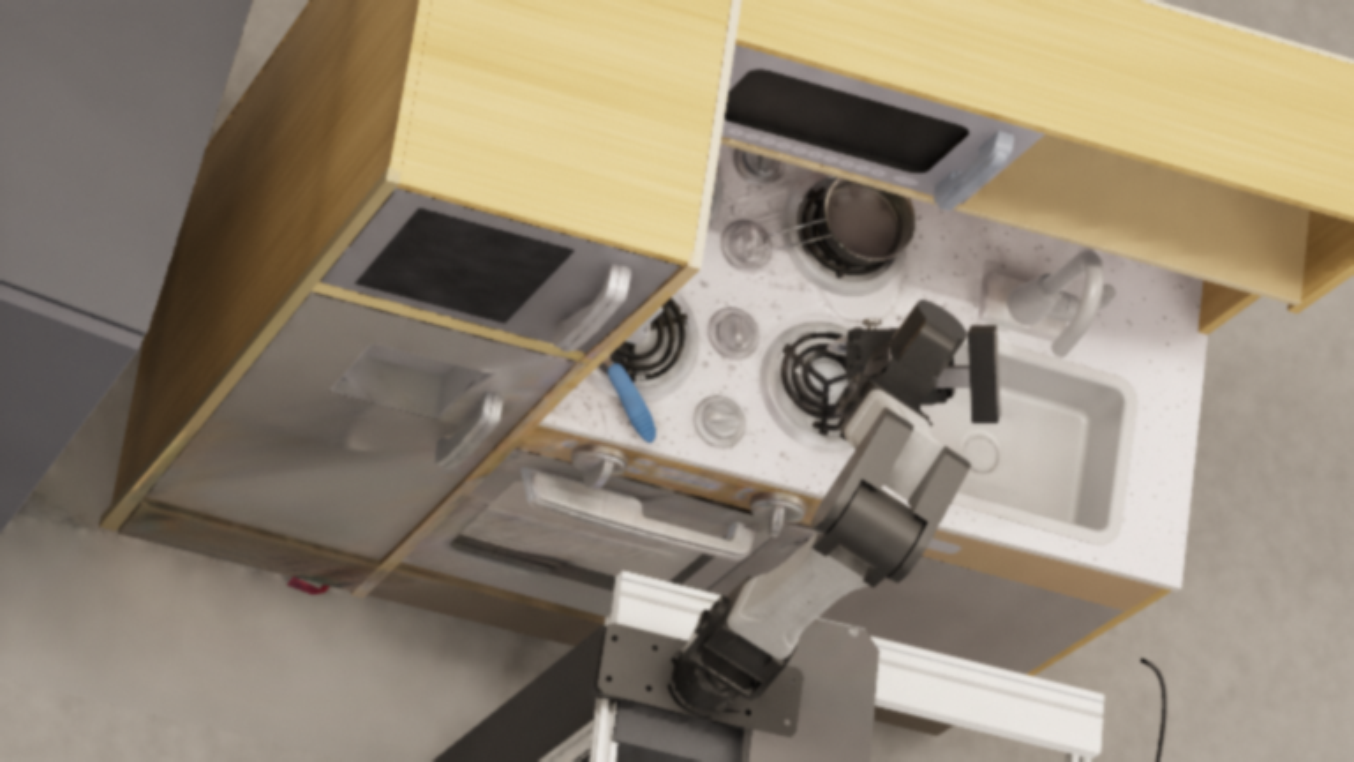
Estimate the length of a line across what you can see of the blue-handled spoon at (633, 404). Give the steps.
Actual size ≈ 8.4 cm
Opposite edges: (613, 363), (652, 440)
Apparent size = √((652 - 613)² + (440 - 363)²) = 86 px
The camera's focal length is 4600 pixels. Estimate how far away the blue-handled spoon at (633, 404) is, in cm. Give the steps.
Distance from the camera = focal length · actual size / apparent size = 4600 · 8.4 / 86 = 449.3 cm
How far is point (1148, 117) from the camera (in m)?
4.26
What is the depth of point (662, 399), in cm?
450.4
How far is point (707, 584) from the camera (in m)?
4.82
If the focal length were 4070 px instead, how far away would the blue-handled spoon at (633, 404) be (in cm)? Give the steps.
Distance from the camera = focal length · actual size / apparent size = 4070 · 8.4 / 86 = 397.5 cm
